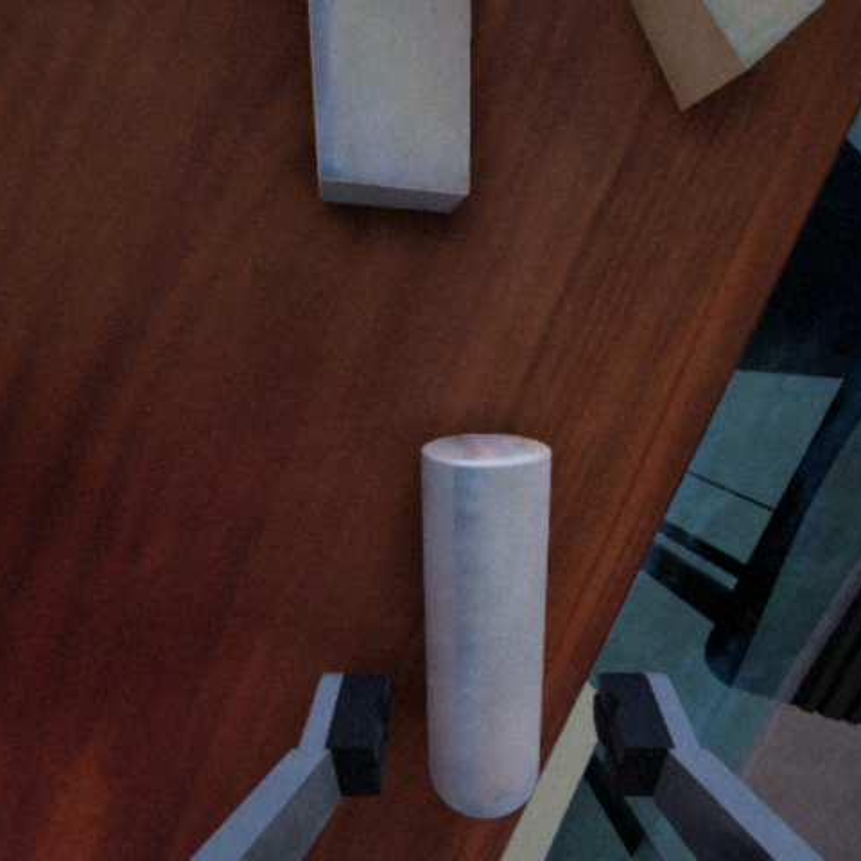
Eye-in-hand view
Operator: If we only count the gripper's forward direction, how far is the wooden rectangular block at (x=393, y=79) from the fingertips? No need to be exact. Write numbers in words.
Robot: three centimetres
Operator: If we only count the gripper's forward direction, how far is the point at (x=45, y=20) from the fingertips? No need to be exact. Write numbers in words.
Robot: three centimetres
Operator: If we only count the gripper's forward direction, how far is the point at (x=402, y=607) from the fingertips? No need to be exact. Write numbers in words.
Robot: two centimetres
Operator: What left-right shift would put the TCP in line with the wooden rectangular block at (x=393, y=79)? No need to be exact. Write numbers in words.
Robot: two centimetres to the left
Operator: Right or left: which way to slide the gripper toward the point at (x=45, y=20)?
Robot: left
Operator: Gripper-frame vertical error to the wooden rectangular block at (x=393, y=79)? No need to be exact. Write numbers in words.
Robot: twelve centimetres up
